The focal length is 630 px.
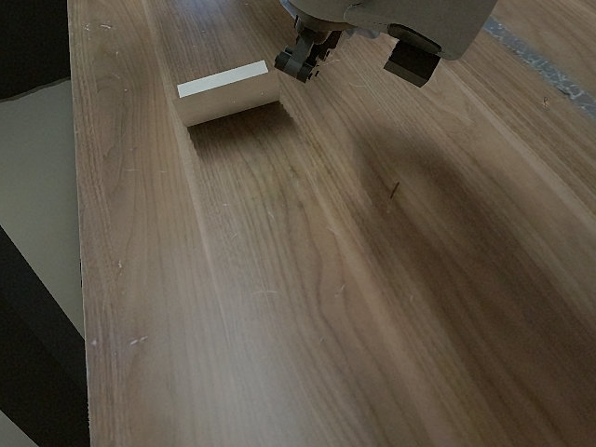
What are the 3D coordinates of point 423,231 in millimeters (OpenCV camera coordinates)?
(99, 6, 506)

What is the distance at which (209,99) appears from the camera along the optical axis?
0.595 metres

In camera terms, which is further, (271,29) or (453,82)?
(271,29)

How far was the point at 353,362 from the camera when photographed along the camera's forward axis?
43.4cm

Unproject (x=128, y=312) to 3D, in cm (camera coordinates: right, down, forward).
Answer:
(-13.5, 7.1, 49.8)

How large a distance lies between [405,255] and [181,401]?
200 millimetres

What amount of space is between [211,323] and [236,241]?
0.272ft

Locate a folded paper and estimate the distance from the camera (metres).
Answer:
(247, 88), 0.598 metres

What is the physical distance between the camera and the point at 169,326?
481 mm

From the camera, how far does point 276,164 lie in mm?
592

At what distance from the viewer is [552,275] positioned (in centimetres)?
45.7

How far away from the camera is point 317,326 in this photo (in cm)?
46.0

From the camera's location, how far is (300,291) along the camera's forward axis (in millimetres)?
484

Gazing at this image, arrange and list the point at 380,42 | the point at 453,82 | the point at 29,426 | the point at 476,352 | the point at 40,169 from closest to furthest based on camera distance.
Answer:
the point at 476,352 < the point at 453,82 < the point at 380,42 < the point at 29,426 < the point at 40,169

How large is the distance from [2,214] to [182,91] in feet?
5.070

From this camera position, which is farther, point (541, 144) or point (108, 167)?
point (108, 167)

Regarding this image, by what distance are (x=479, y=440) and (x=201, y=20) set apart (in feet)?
2.057

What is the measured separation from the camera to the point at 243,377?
1.444 feet
